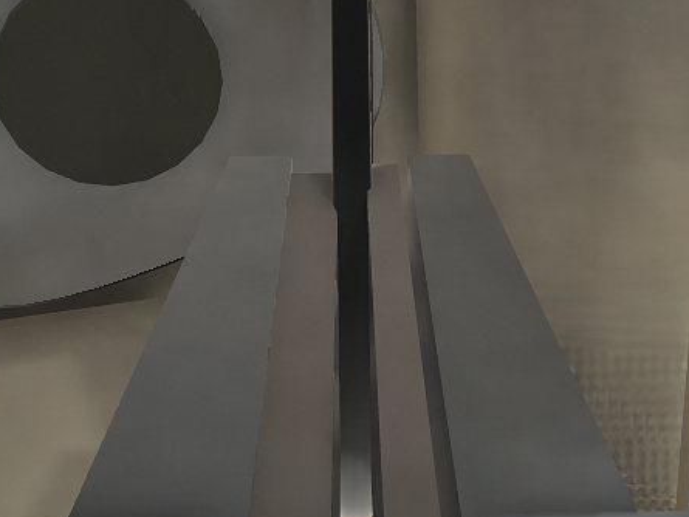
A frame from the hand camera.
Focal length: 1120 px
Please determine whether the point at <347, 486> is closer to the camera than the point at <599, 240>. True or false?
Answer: true
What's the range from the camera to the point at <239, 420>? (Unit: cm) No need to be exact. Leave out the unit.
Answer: 5
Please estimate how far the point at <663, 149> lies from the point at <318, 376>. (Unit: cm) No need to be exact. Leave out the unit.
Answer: 4
